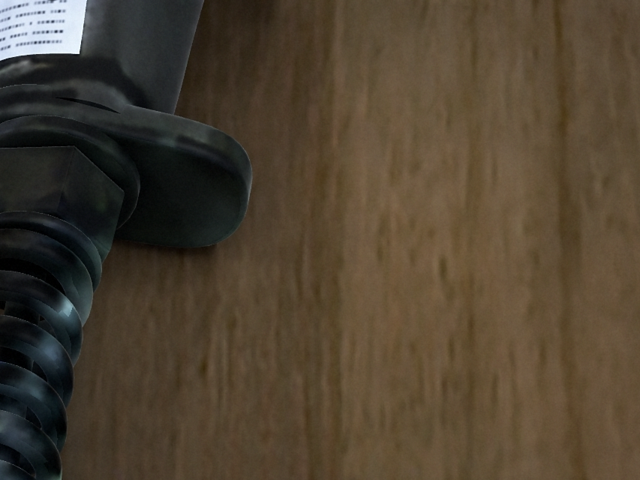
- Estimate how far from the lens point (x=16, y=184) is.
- 50.4 centimetres
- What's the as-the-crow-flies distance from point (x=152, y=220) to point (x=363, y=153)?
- 5.2 centimetres
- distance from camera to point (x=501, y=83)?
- 57.9 centimetres
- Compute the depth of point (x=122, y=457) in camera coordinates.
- 50.3 centimetres
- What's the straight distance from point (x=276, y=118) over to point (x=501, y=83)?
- 4.7 centimetres
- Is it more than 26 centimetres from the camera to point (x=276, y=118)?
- yes
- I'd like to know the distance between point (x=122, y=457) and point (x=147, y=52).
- 7.4 centimetres
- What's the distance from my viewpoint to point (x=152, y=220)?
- 52.9 centimetres
